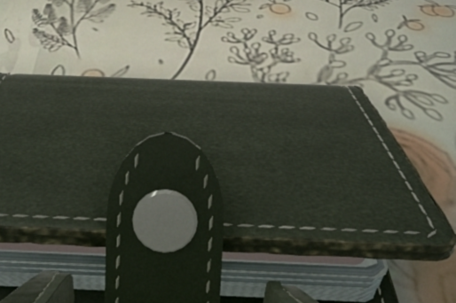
Going 1 inch along the direction the fingers point: short of pixel x=233, y=264 still? -> No.
Would the tool's pointing direction hit within 0.37 inches of pixel x=107, y=169? -> No.
